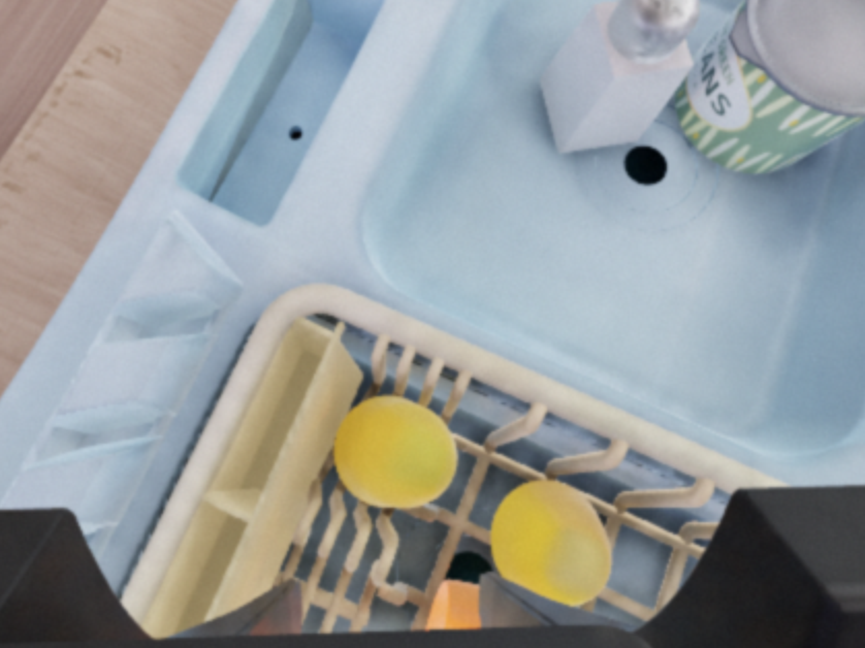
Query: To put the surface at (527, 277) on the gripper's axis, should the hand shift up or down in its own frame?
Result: Up
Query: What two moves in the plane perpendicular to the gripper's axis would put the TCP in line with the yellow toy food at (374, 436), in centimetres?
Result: 0.3 centimetres to the left, 1.4 centimetres up
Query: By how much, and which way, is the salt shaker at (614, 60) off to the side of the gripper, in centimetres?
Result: 7.8 centimetres to the right
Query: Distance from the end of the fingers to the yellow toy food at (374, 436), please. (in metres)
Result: 0.041 metres
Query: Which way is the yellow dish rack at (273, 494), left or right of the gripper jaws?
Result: Left
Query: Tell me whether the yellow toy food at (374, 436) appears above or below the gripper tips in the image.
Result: Above
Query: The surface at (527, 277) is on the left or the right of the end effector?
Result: Right
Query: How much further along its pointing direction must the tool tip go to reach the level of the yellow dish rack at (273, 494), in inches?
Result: 1.2 inches
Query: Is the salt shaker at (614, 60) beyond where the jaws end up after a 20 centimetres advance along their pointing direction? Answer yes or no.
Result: No
